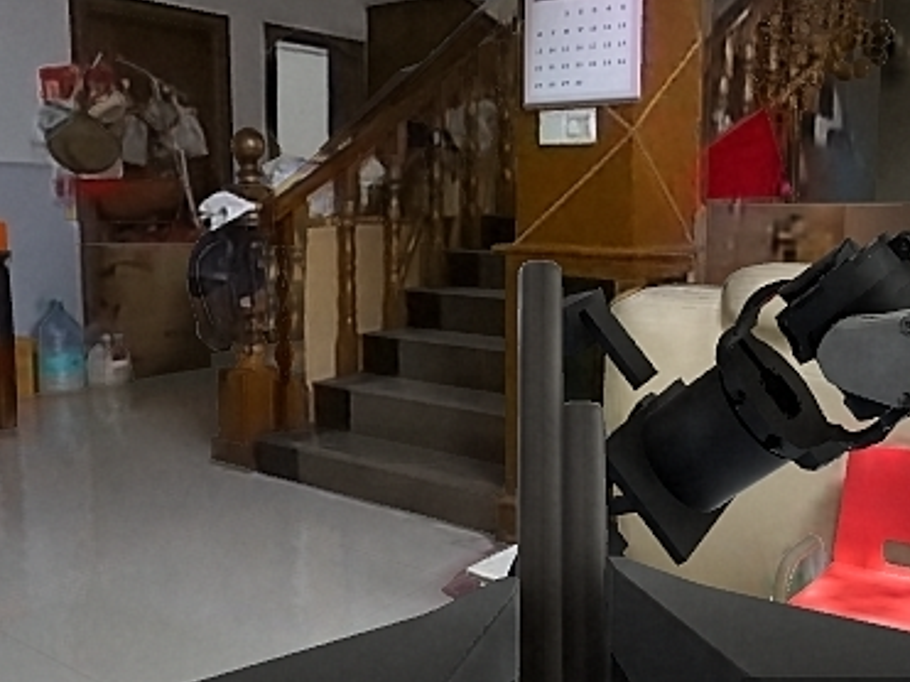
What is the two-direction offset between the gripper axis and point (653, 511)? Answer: Shift 0.04 meters to the right and 0.11 meters down.
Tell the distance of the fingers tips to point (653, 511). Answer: Estimated at 0.31 meters.
